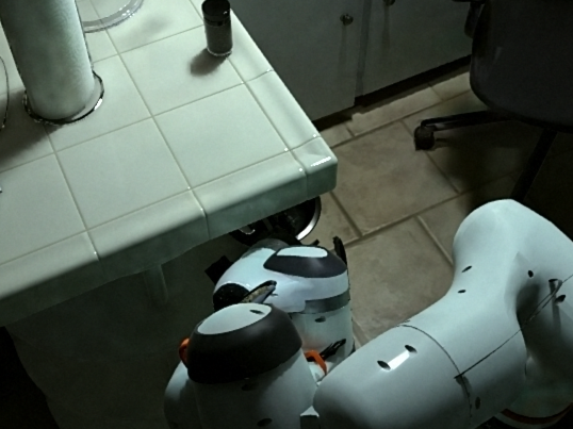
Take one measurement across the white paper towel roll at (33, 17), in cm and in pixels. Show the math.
True size ≈ 10.3 cm
Opposite edges: (2, 26), (75, 7)
Size in the image = √((75 − 2)² + (26 − 7)²) = 75 px
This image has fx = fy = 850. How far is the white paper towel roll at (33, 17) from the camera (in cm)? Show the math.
Depth = focal length × true size ÷ size in the image = 850 × 10.3 ÷ 75 = 116.7 cm
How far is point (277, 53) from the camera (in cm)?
214.3
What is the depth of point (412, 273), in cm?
215.2
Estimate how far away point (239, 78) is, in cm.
132.5
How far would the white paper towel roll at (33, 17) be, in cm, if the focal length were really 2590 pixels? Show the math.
Depth = focal length × true size ÷ size in the image = 2590 × 10.3 ÷ 75 = 355.7 cm
